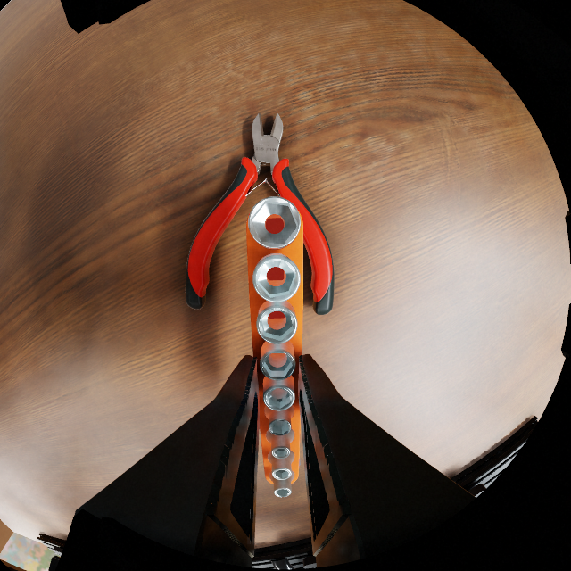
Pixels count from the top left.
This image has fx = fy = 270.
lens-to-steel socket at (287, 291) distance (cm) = 8.5
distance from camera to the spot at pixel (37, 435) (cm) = 16.7
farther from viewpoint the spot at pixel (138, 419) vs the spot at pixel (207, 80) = spot at pixel (138, 419)
